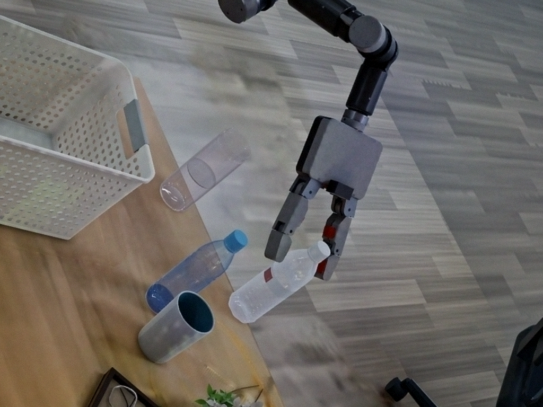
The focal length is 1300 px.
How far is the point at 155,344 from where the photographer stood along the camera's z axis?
213.4 centimetres

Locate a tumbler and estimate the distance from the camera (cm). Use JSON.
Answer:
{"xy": [171, 323], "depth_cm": 210.4}

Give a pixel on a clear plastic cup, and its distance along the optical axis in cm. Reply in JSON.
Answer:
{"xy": [227, 155], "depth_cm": 232.8}

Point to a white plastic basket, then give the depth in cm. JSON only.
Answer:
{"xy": [22, 175], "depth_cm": 197.8}

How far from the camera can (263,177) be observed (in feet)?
13.554

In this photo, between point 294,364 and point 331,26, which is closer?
point 331,26

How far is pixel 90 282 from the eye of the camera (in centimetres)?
216.1

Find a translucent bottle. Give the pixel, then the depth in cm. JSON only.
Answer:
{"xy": [300, 264], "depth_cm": 228.7}

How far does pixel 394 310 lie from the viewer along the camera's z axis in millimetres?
4244

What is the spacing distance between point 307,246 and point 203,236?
1.659 meters

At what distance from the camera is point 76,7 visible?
12.871 feet

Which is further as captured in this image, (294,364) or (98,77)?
(294,364)

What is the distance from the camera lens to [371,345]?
4039mm

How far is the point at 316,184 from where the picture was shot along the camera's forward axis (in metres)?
2.291

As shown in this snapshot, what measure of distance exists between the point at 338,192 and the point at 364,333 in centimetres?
181.5

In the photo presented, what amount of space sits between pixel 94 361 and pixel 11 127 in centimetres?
44.4

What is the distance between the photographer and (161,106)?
395.3 centimetres

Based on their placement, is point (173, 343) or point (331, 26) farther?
point (331, 26)

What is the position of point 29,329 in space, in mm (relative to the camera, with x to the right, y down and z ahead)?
(-373, 195, 2006)

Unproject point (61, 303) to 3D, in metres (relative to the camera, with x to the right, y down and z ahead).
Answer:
(-0.337, 0.160, 2.086)

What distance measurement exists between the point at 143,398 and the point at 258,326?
163.1 centimetres
